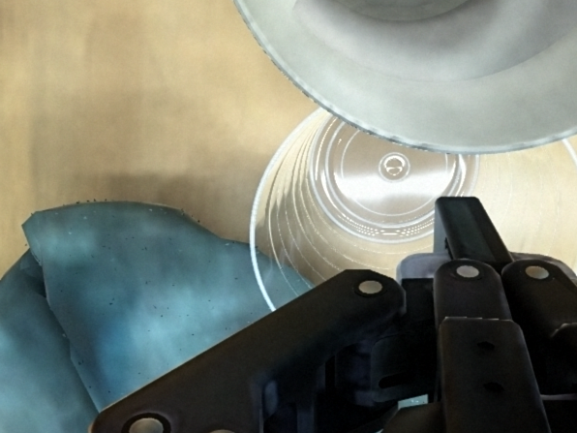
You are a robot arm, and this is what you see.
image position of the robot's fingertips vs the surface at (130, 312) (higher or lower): higher
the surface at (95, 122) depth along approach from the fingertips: 82mm
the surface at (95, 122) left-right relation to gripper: left
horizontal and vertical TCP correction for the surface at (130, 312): left: 89mm, down: 34mm
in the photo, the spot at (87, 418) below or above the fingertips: below
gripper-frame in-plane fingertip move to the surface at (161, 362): left: 81mm, down: 51mm
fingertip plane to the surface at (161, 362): 15mm
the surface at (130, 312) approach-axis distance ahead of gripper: 16mm
